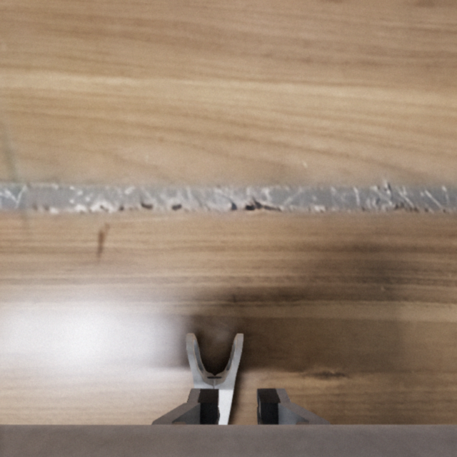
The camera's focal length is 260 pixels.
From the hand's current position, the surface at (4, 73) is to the left.
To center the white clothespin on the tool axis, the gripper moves 0.1 in to the left and 0.3 in up.
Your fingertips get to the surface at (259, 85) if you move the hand 0.8 in to the right, 8.3 in up and 1.5 in forward.
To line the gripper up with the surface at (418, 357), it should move 4.9 in to the right and 0.4 in up.
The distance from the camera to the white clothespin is 6.1 in.
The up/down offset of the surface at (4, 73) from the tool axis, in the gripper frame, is 8.6 in up.
